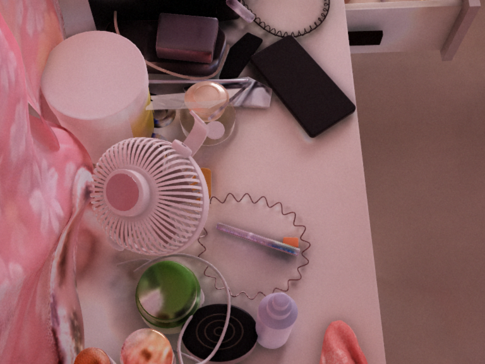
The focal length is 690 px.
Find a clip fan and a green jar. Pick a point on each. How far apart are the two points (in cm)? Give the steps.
Clip fan: at (147, 196), depth ≈ 67.7 cm
Green jar: at (159, 287), depth ≈ 74.5 cm
Gap across the image ≈ 10.0 cm
Depth gap = 74.5 - 67.7 = 6.8 cm
Straight-line distance = √(gap across the image² + depth gap²) = √(10.0² + 6.8²) = 12.1 cm
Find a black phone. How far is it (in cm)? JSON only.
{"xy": [322, 107], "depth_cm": 87.9}
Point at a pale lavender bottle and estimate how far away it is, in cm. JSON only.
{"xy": [275, 318], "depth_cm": 64.8}
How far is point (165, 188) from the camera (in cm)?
67.9
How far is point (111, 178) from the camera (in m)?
0.686
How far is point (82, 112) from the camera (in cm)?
74.9
